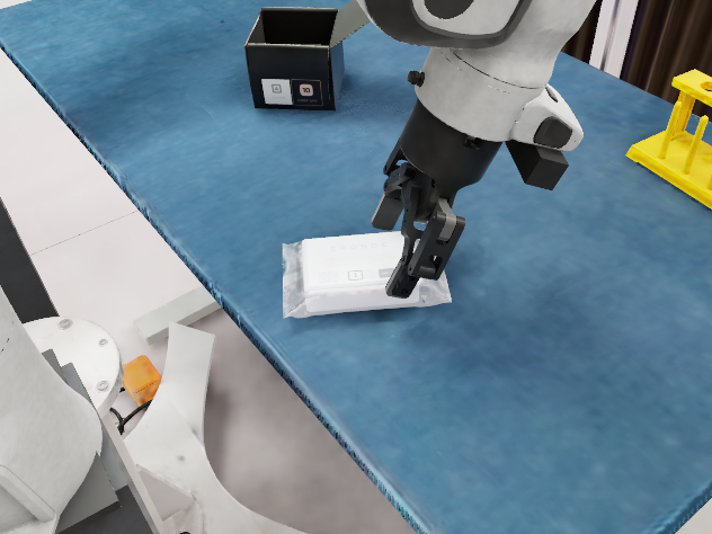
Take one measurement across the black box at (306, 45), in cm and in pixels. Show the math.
Physical span ≈ 13.4 cm
Endpoints: (305, 110), (308, 7)
Span in the image = √((308 − 305)² + (110 − 7)²) = 103 px
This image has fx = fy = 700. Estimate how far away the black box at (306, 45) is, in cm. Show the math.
Depth = focal length × physical span / span in the image = 700 × 13.4 / 103 = 91.1 cm
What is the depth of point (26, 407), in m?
0.458
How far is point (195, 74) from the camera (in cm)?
95.6
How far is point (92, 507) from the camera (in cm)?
49.9
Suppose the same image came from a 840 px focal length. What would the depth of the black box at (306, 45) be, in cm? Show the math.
Depth = focal length × physical span / span in the image = 840 × 13.4 / 103 = 109.3 cm
